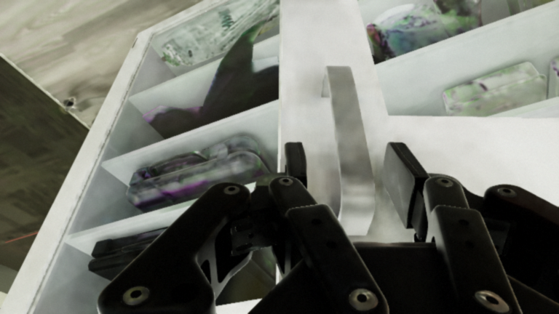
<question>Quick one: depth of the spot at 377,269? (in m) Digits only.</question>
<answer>0.09</answer>
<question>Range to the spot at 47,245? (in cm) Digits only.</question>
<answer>70</answer>
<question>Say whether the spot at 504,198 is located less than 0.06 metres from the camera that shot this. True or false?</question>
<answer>false</answer>
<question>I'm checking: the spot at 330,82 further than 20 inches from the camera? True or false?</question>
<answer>false</answer>
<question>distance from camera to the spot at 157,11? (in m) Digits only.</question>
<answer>1.34</answer>
